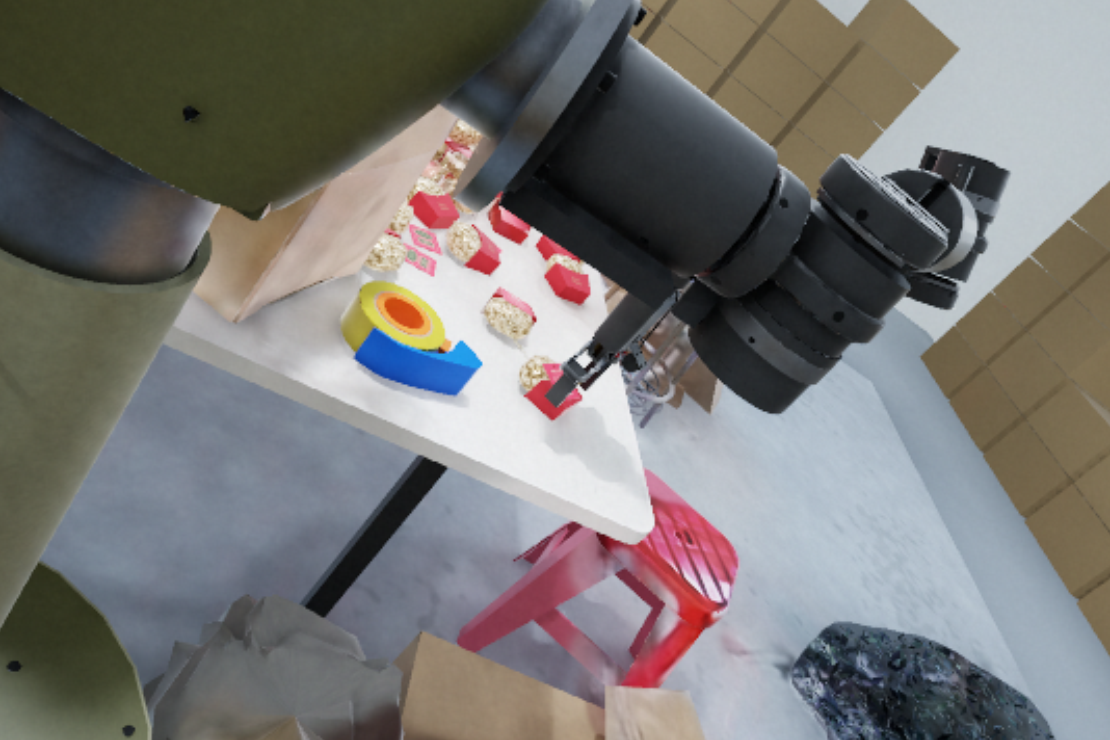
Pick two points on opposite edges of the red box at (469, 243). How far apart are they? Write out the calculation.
Actual size ≈ 9.6 cm
Opposite edges: (451, 225), (495, 270)
Size in pixels = √((495 - 451)² + (270 - 225)²) = 63 px
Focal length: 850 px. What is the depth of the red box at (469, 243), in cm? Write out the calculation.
Distance from the camera = focal length × actual size / size in pixels = 850 × 9.6 / 63 = 129.5 cm
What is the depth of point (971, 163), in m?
0.754
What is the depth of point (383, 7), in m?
0.364
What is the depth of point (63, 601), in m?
0.938
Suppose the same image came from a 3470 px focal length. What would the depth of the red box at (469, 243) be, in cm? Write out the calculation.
Distance from the camera = focal length × actual size / size in pixels = 3470 × 9.6 / 63 = 528.8 cm
